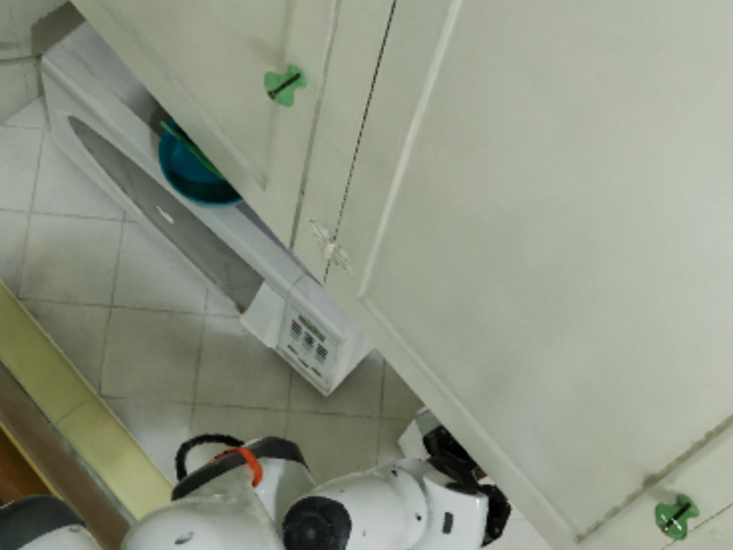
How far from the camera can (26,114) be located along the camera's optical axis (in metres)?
2.068

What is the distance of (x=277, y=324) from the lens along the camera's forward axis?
6.112ft

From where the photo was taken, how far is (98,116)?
180.4 cm

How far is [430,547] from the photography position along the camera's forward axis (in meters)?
1.670

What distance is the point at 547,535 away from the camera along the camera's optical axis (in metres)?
1.604

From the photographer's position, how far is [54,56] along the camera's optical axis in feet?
5.933

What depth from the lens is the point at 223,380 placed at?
1.989 meters

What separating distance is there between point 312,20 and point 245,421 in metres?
0.833

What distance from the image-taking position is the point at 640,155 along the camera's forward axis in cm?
97.4

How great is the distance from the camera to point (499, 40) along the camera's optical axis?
1.025 metres

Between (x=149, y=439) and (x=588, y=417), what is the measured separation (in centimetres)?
76.4

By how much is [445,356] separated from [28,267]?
2.234 feet

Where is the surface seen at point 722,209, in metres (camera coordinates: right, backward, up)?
(0.202, -0.937, 0.037)

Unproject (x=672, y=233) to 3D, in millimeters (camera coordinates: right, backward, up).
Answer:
(186, -1005, 25)

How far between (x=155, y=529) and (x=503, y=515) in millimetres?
554

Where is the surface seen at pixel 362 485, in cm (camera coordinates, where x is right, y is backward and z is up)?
(-0.3, -160.3, -19.9)
